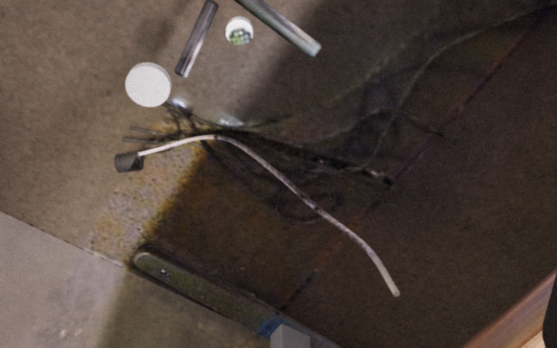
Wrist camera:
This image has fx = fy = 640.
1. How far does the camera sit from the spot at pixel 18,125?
It's 47.0 in away.
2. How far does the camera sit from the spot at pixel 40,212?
It's 51.3 in away.
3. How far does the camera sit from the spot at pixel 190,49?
It's 27.6 in away.
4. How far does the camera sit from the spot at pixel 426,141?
It's 47.8 in away.
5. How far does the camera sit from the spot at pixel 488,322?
It's 58.0 in away.
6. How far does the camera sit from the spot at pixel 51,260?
It's 50.3 in away.
